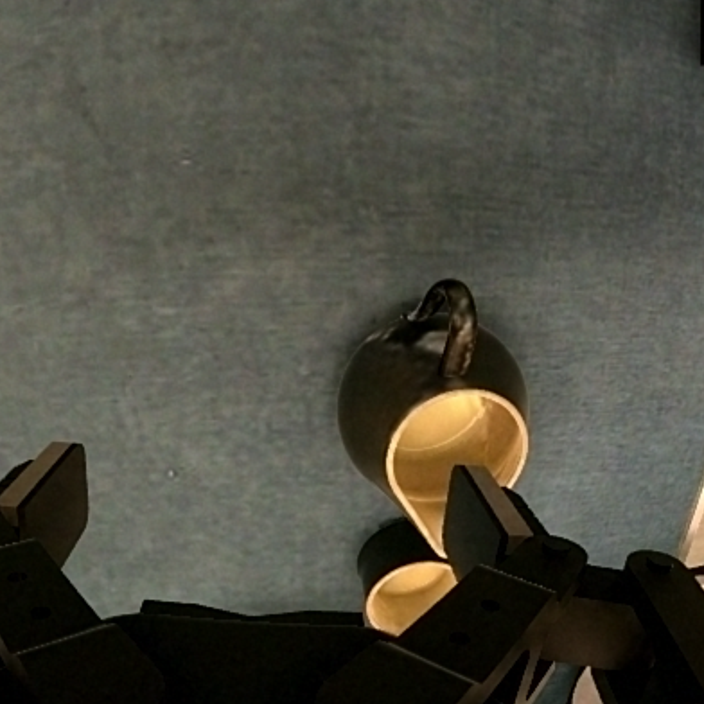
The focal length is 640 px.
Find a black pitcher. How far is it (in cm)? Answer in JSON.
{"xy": [458, 406], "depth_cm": 32.1}
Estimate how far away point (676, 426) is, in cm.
34.0
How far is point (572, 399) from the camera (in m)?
0.328
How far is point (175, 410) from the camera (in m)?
0.317
